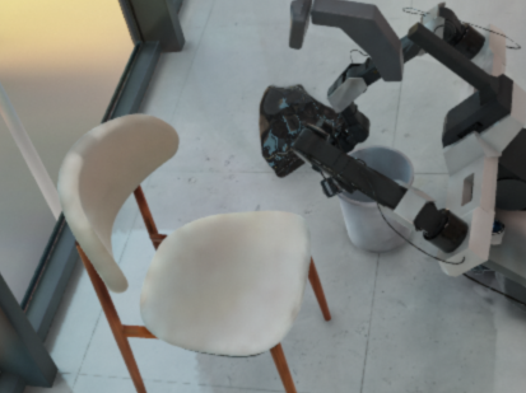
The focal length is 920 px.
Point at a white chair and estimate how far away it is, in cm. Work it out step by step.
Pixel: (205, 302)
Opposite edges: (109, 326), (311, 243)
Span in pixels = √((311 − 109)² + (326 − 243)²) = 218 px
Actual span ≈ 51.3 cm
Distance from the camera = focal length × actual span ÷ span in pixels = 920 × 51.3 ÷ 218 = 216.5 cm
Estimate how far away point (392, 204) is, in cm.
201.6
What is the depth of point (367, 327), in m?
2.488
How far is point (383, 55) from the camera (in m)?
2.119
